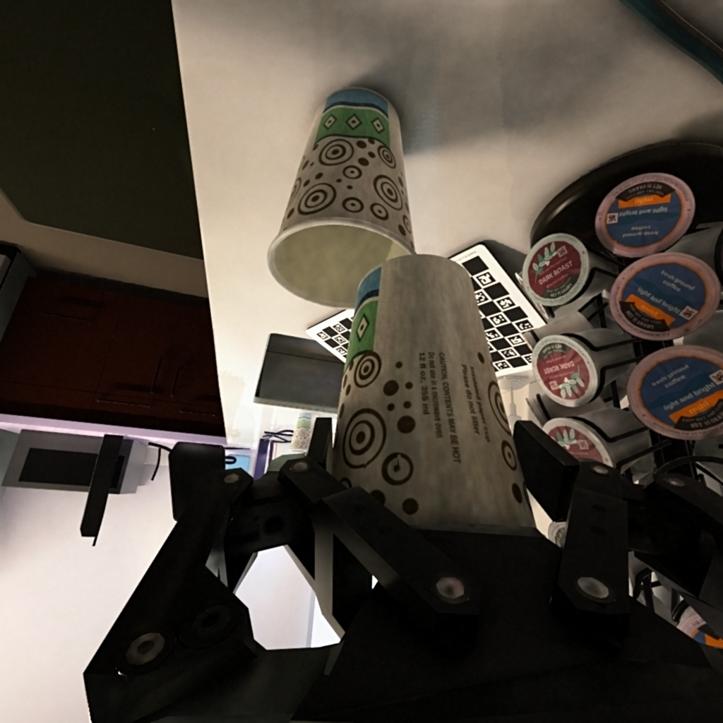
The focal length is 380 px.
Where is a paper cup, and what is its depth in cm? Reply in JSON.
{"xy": [337, 194], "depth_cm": 19.2}
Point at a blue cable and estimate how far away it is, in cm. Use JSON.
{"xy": [683, 37], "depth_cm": 18.9}
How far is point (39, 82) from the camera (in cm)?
112.7
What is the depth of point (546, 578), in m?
0.078
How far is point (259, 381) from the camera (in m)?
1.115
